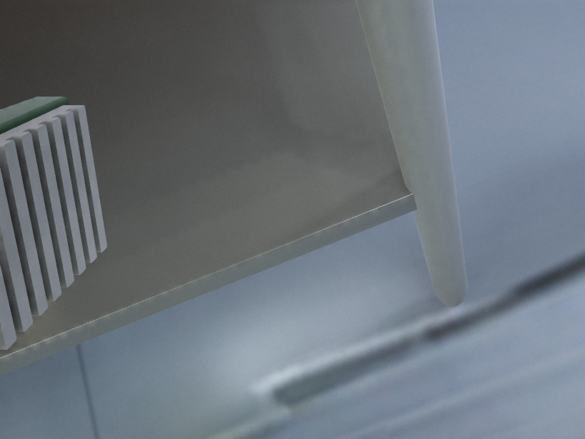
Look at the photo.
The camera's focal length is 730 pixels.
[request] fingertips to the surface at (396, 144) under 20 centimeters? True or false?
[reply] False.
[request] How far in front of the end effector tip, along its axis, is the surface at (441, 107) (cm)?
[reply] 33.2
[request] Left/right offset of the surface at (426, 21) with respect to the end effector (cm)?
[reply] 1.6 right
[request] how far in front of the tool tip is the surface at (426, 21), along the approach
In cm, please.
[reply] 26.8
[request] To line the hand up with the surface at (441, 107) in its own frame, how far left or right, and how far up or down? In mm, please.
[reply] 30 right, 57 down
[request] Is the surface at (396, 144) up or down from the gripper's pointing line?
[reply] down
